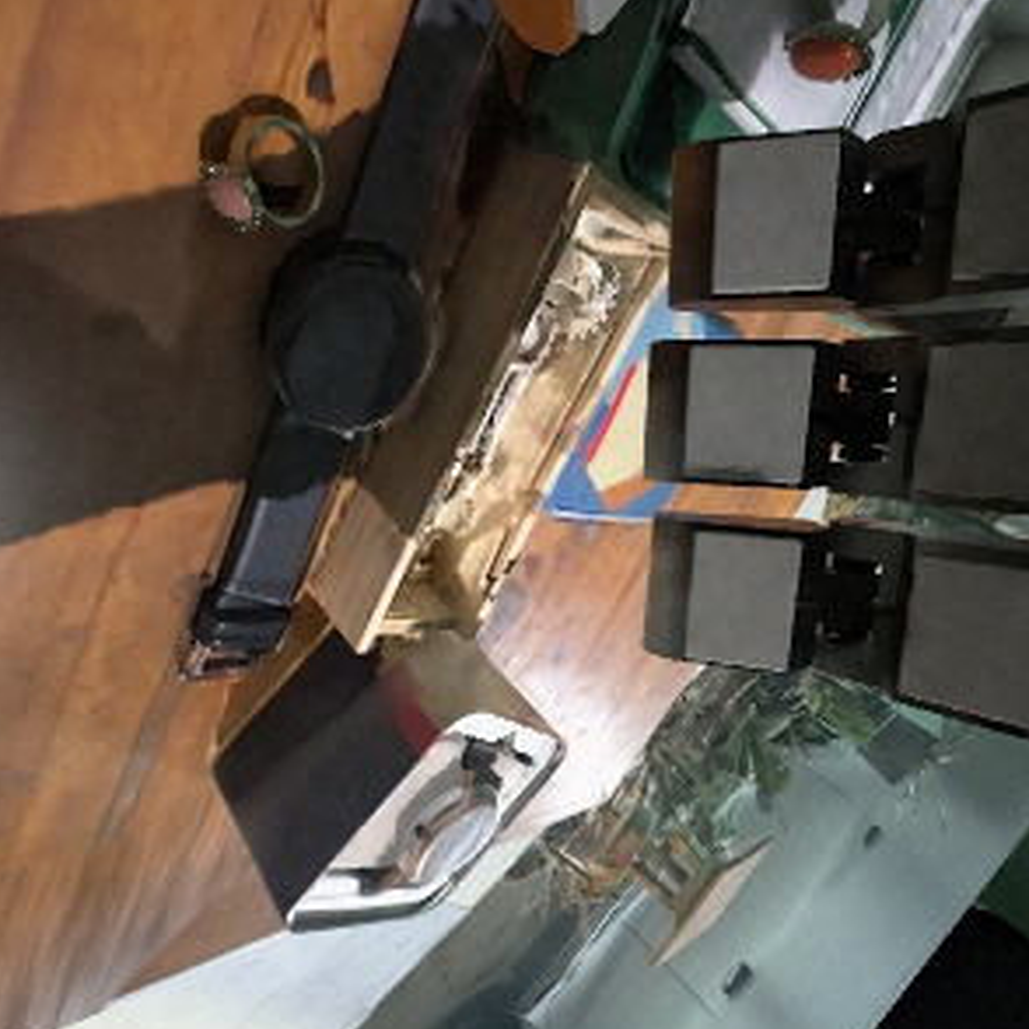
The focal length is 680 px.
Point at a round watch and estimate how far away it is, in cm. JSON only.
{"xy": [456, 813], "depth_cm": 22.5}
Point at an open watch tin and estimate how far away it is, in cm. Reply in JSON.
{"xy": [327, 740], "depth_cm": 21.6}
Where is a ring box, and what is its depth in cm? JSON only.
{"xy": [470, 393], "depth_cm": 18.5}
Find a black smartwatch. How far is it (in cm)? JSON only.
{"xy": [355, 330], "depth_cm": 17.3}
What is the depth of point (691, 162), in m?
0.127
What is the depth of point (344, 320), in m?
0.170
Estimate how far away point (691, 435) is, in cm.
13.4
